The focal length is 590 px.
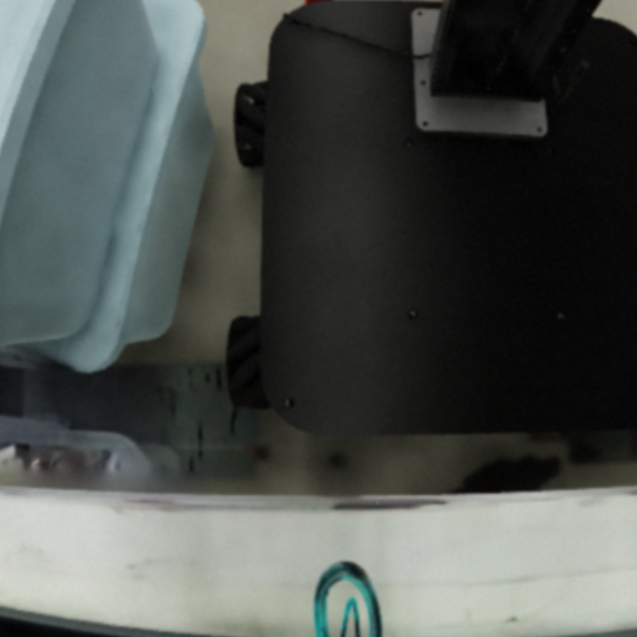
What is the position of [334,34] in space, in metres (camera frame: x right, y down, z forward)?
(0.017, -0.387, 0.748)

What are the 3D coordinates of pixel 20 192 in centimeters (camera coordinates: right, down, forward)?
(-26.0, -11.3, 46.9)

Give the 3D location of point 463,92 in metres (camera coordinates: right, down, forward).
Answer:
(0.171, -0.276, 0.671)

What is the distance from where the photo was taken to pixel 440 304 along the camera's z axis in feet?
2.302

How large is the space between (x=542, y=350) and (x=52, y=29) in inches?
24.57

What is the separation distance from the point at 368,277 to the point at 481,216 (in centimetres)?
16.1

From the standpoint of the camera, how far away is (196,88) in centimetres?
85.2

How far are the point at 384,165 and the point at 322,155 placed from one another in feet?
0.261

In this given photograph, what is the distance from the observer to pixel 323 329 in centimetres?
70.8

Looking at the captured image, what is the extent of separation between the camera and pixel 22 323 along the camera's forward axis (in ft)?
1.763

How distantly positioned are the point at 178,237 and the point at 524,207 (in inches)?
21.85

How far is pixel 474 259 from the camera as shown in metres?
0.704

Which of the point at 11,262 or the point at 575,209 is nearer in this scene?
the point at 11,262

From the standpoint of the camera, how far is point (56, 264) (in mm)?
580

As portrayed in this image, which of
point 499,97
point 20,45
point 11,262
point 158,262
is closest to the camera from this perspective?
point 20,45

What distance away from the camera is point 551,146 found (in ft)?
2.341

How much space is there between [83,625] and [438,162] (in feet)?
2.132

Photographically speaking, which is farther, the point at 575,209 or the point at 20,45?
the point at 575,209

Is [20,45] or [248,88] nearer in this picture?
[20,45]

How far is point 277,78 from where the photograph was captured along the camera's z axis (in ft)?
2.450

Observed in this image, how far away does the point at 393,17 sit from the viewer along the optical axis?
74.6 centimetres

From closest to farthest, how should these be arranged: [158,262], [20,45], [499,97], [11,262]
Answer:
[20,45], [11,262], [499,97], [158,262]

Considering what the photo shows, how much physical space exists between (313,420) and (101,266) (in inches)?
12.84
